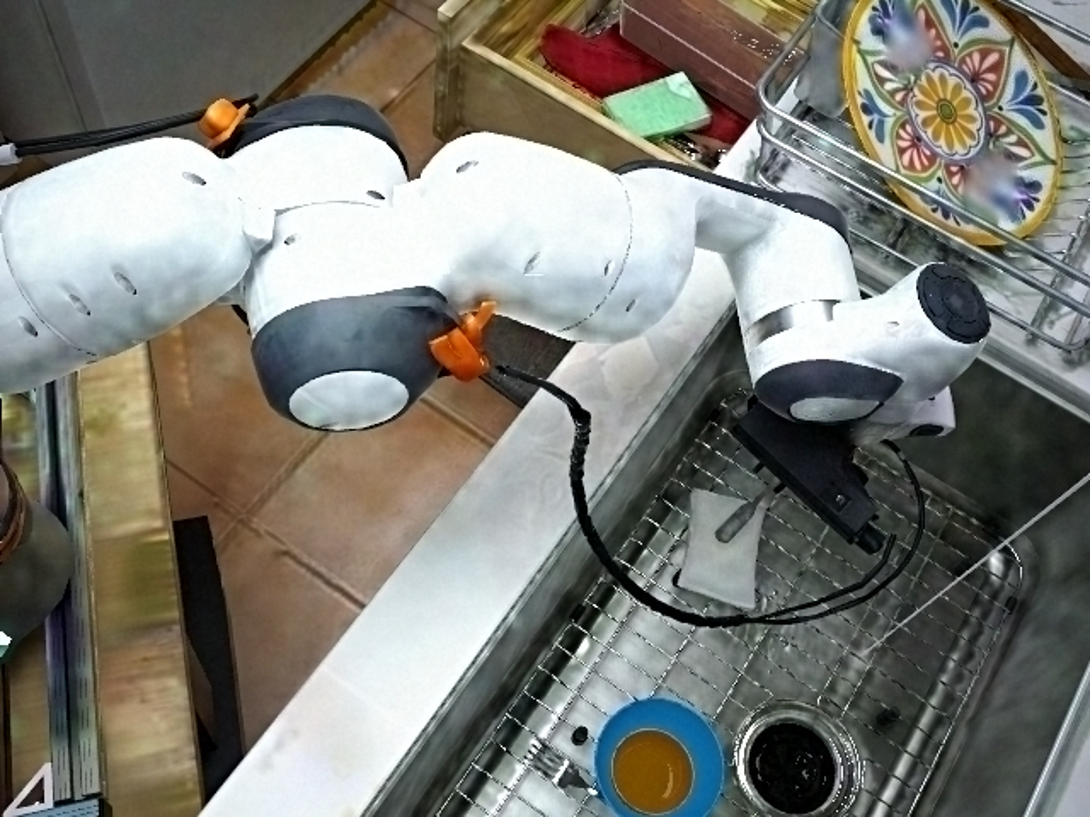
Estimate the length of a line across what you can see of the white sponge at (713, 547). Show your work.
Physical size ≈ 7.2 cm
Opposite edges: (686, 544), (757, 554)
Apparent size = √((757 - 686)² + (554 - 544)²) = 72 px
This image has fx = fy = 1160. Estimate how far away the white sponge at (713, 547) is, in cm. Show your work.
Distance = focal length · physical size / apparent size = 1160 · 7.2 / 72 = 116.0 cm
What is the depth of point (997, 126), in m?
1.088
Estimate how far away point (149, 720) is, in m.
1.016
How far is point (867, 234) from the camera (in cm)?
109.1
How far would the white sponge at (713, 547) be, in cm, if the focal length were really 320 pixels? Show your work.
Distance = focal length · physical size / apparent size = 320 · 7.2 / 72 = 32.0 cm
